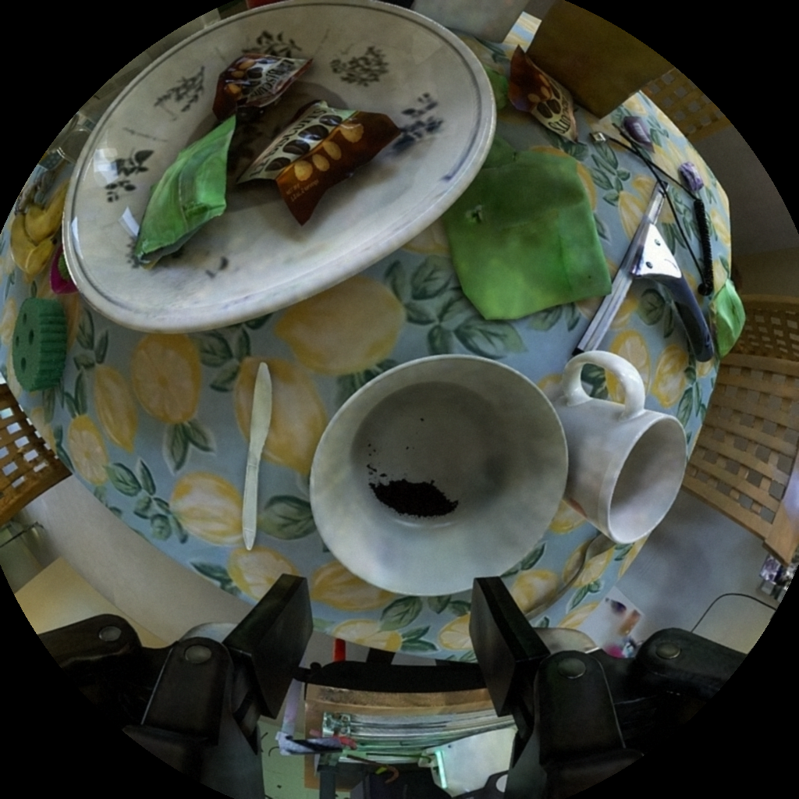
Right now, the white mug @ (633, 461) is 21 centimeters from the gripper tips.
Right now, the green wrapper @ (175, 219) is 24 centimeters from the gripper tips.
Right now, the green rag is 24 centimeters from the gripper tips.
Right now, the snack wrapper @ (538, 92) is 38 centimeters from the gripper tips.
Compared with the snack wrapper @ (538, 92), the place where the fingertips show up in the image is lower.
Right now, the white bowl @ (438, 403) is 14 centimeters from the gripper tips.
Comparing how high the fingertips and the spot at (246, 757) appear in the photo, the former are higher.
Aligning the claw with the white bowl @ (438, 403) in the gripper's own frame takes 3 centimeters to the right and 7 centimeters up.
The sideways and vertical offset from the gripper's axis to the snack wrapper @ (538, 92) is 13 centimeters to the right and 35 centimeters up.
